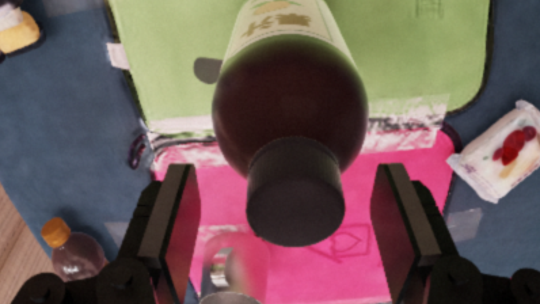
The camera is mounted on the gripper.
Input: How far across, left or right, is the steel pitcher seen at (231, 253) from the jaws? Give it in inches. No need to be exact. Reply in plain English.
Output: Maybe 2 in left.
Input: How far across, left or right, is the spot at (220, 80) from the jaws? Give it in inches. No need to be exact. Reply in plain English.
Output: Maybe 1 in left.
Input: How far across, left or right, is the spot at (466, 158) from the jaws? Give it in inches. No need to be exact. Reply in plain English.
Output: Maybe 7 in right.
Input: Report the depth value at the dark juice bottle seen at (301, 40). Give it in inches. No need to be exact. Reply in plain English.
Output: Depth: 6 in.
Input: Determine if the end effector, advanced 2.5 in along its pointing direction, would still be short of the steel pitcher seen at (231, 253). (Y/N)
Output: Y
Input: What's the approach distance from the fingertips to the spot at (466, 158)? Give it in inches. No need to be exact. Reply in plain English.
Output: I'd say 7 in.
